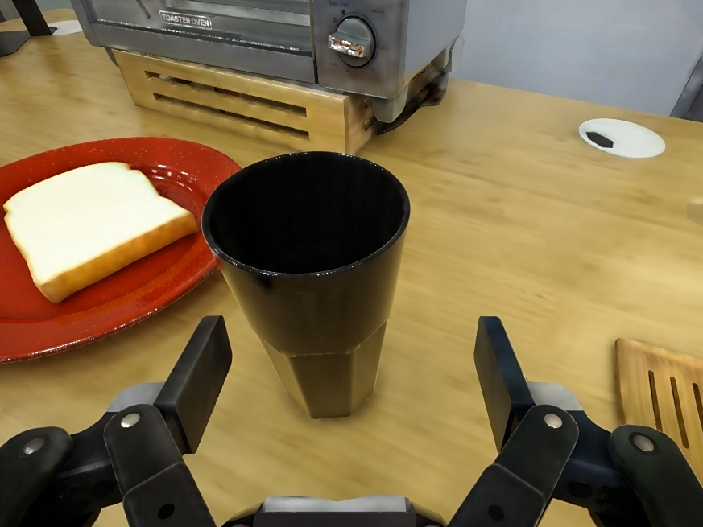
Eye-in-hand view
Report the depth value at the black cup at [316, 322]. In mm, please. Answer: Estimated at 145 millimeters.
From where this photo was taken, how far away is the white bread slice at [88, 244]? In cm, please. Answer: Looks like 30.0 centimeters.
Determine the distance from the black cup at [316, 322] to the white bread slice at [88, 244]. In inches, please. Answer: Close to 9.3 inches.
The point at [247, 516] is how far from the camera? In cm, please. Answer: Looks like 8.2 centimeters.
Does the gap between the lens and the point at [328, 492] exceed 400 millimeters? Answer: no
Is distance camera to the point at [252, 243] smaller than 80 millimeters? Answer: no
